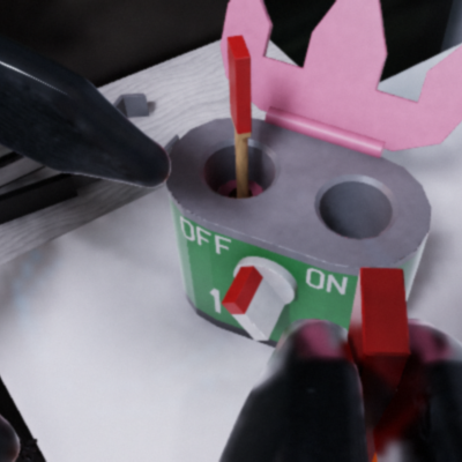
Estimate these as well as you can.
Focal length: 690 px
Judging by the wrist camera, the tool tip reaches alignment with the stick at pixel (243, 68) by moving up.
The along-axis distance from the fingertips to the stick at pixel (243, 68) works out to 14.5cm.
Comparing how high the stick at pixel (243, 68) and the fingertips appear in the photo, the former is higher.
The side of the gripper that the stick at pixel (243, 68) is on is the left.
